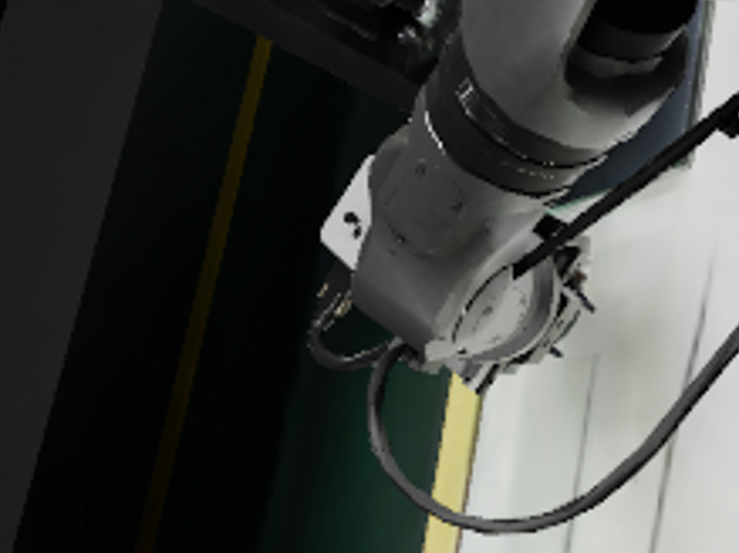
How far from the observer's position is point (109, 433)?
4.020 ft

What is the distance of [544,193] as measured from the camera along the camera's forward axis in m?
0.403

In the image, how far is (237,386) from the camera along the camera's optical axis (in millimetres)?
1025

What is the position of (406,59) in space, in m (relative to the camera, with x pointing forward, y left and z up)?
(0.687, -0.019, 0.119)

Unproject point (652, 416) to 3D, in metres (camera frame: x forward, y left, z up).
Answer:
(0.610, -0.136, -0.069)

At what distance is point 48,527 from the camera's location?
127.4 cm

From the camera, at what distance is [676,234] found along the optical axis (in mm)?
648

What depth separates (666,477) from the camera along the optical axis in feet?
1.927

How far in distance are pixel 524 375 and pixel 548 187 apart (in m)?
0.319

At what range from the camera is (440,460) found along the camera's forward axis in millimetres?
739

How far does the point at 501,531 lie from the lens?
0.436 metres

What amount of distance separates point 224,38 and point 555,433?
0.842 meters

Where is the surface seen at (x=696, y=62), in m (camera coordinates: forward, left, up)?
(0.677, -0.170, 0.111)

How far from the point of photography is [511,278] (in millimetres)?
464
